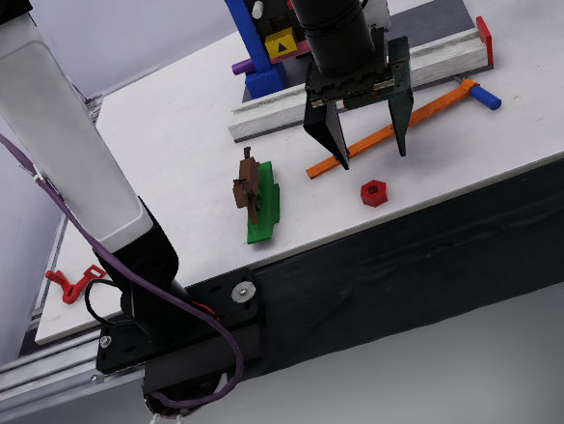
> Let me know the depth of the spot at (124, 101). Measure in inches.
~40.7 inches
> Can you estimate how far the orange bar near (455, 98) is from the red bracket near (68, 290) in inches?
~22.8 inches
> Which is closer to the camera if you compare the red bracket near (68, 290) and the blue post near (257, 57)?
the red bracket
